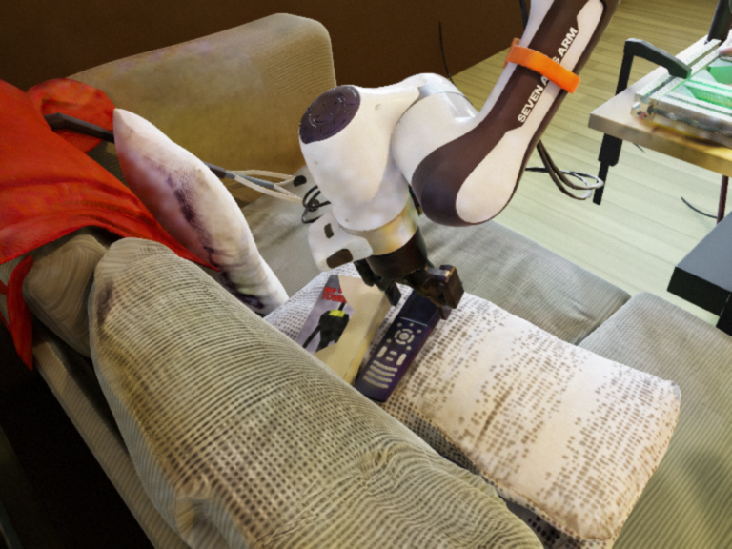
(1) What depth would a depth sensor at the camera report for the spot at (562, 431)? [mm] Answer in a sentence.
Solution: The range from the camera to the spot at (562, 431) is 716 mm.
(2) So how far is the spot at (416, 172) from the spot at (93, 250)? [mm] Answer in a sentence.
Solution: The 3D distance between the spot at (416, 172) and the spot at (93, 250) comes to 346 mm.
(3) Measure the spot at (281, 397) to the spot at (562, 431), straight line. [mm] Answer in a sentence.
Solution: As the crow flies, the spot at (281, 397) to the spot at (562, 431) is 388 mm.
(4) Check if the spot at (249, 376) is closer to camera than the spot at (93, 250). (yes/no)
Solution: yes
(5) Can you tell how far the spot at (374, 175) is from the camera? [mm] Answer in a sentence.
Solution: The camera is separated from the spot at (374, 175) by 585 mm.
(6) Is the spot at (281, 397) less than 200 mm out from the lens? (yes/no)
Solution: no
